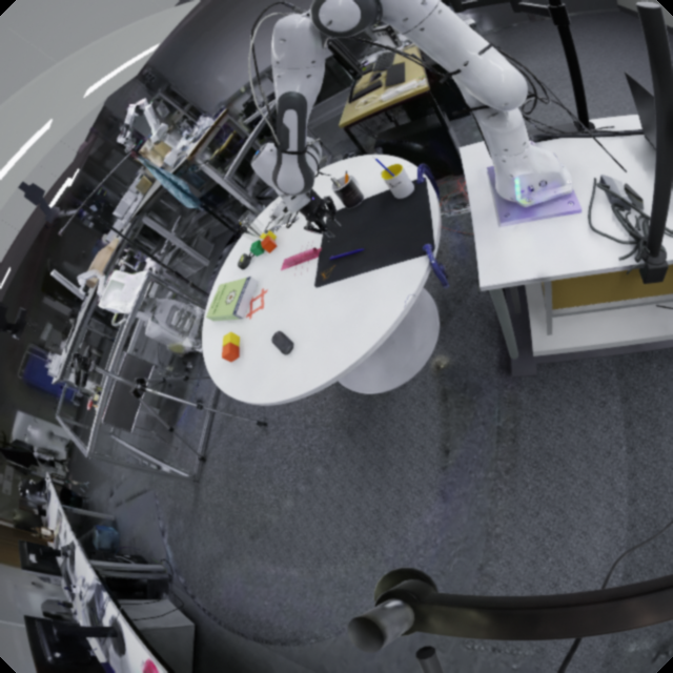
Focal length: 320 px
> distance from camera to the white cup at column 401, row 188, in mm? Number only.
982
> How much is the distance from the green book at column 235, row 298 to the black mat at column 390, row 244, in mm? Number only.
695
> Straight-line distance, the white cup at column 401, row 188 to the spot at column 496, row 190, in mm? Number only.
341
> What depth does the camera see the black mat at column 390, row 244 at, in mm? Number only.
959
